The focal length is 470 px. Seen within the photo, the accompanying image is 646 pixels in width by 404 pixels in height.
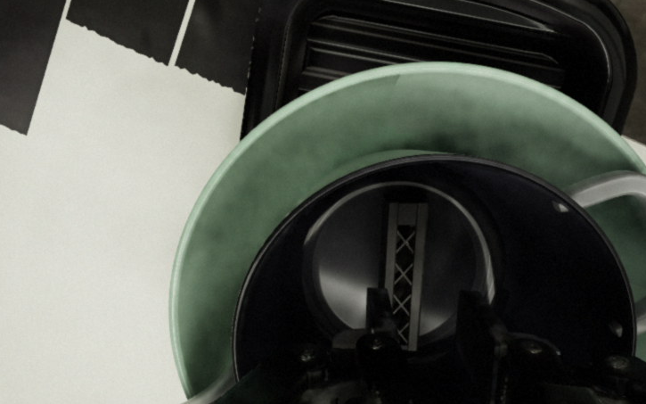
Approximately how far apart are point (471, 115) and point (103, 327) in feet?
0.684

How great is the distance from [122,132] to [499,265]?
0.185m

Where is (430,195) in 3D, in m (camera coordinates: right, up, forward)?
(0.047, 0.003, 0.207)

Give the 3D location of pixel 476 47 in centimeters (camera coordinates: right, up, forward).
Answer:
(6.8, 6.8, 20.8)

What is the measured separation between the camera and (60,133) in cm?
22.3

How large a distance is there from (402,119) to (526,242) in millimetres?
72

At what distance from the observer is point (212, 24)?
0.211m

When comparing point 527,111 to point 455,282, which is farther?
point 455,282

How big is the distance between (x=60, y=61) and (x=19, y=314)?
0.132 m

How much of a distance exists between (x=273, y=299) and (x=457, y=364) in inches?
3.57

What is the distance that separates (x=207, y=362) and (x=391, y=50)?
0.150 meters

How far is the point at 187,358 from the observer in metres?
0.160

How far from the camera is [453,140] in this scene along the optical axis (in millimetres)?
192

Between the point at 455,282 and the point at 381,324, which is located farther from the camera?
the point at 455,282

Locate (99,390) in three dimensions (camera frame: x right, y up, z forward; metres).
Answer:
(-0.121, -0.102, 0.253)

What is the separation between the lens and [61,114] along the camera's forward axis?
0.221 meters

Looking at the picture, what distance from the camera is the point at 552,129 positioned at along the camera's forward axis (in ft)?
0.516

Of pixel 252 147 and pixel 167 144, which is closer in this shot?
pixel 252 147

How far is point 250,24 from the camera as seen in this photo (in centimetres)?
21.1

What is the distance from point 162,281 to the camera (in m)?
0.239

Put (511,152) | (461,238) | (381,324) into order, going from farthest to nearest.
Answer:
1. (461,238)
2. (511,152)
3. (381,324)

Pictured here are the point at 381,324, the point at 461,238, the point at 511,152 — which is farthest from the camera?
the point at 461,238

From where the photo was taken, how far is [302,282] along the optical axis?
21.5cm
